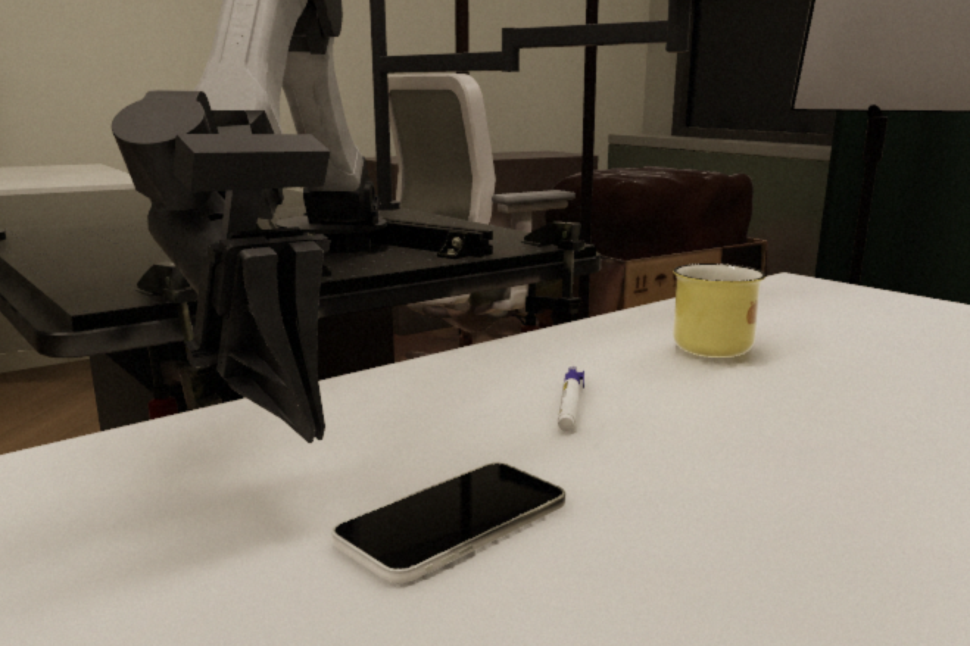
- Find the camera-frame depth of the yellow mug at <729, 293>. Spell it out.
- Eight hundred forty-one millimetres
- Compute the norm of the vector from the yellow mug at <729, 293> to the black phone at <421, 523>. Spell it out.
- Four hundred sixty-seven millimetres
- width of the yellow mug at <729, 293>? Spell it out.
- Eighty-seven millimetres
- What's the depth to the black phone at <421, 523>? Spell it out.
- Five hundred ten millimetres
